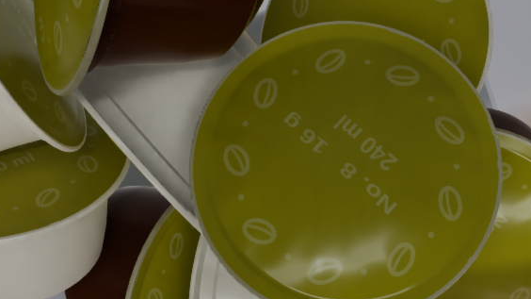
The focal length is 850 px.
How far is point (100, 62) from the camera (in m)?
0.138
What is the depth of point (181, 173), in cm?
16.0
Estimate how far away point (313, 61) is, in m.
0.157
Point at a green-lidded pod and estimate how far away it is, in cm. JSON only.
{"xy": [313, 187], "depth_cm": 14.9}
